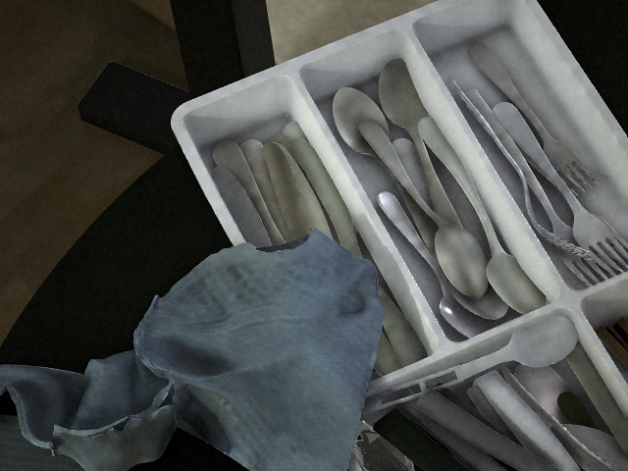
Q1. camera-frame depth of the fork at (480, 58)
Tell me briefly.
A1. Roughly 1.67 m from the viewpoint.

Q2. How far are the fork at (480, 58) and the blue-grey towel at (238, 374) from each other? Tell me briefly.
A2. 0.36 m

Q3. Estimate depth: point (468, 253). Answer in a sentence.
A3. The camera is 1.56 m from point (468, 253).

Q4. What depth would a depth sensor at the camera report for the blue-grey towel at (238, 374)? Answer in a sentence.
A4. I'd say 1.46 m.

